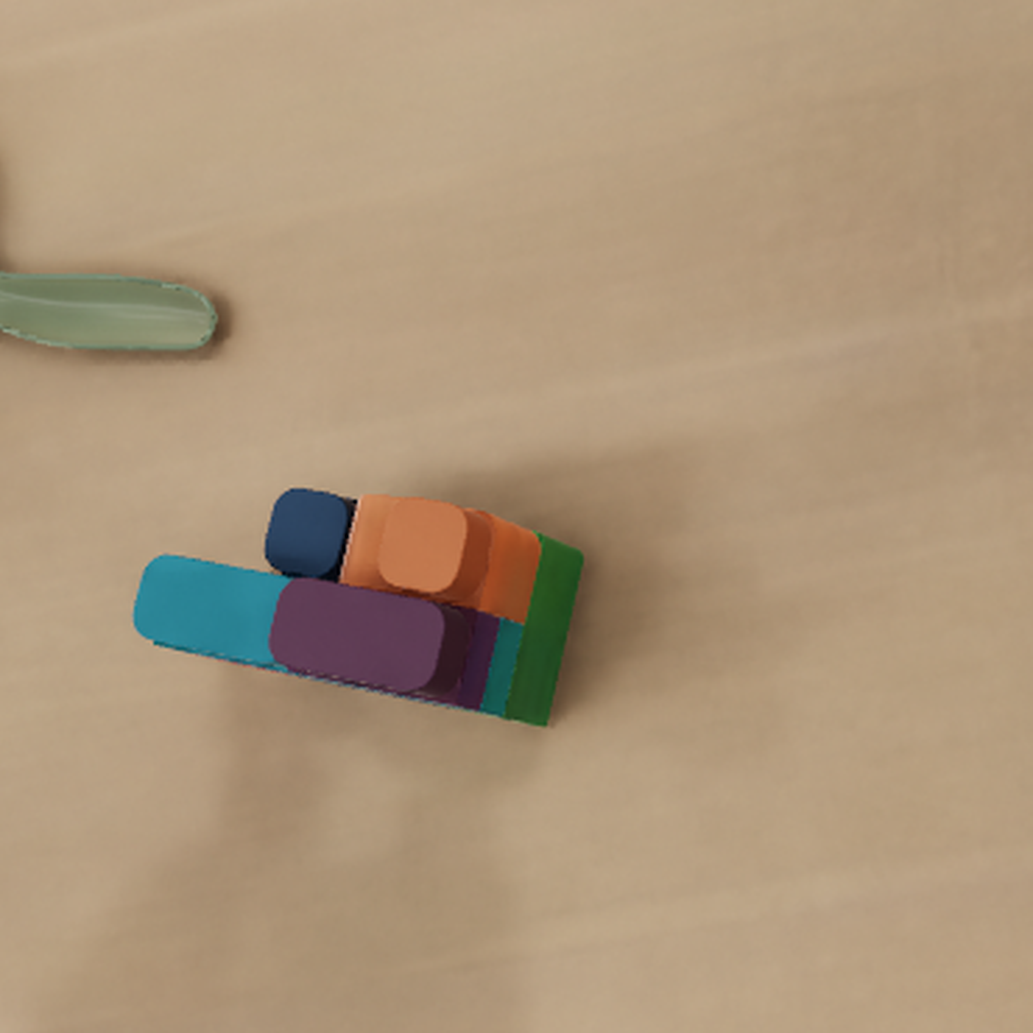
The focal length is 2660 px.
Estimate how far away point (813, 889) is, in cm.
88.2
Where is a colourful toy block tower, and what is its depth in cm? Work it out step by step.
Location: (386, 612)
Edge pixels: (337, 686), (377, 494)
Span in the image = sqrt((377 - 337)**2 + (686 - 494)**2) = 196 px
Physical span ~ 6.5 cm
Depth = focal length * physical span / span in the image = 2660 * 6.5 / 196 = 88.2 cm
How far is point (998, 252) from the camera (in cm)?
92.3
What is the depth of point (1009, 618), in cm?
88.7
